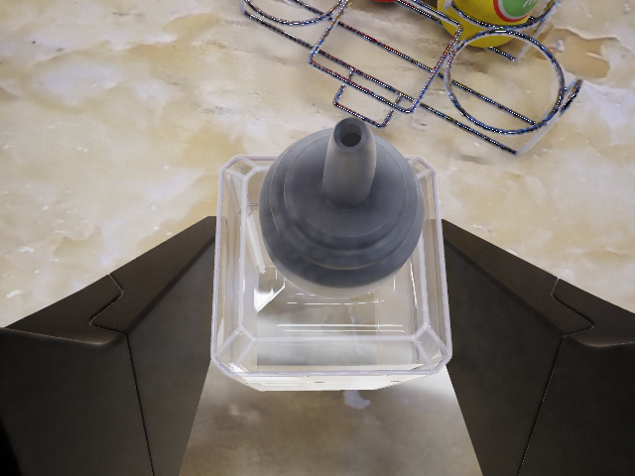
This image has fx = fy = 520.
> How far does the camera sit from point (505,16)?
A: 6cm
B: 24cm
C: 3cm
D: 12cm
B: 24cm
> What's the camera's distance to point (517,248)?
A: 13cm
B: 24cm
B: 24cm
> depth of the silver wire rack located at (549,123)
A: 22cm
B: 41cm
A: 22cm
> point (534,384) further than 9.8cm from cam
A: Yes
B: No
B: No
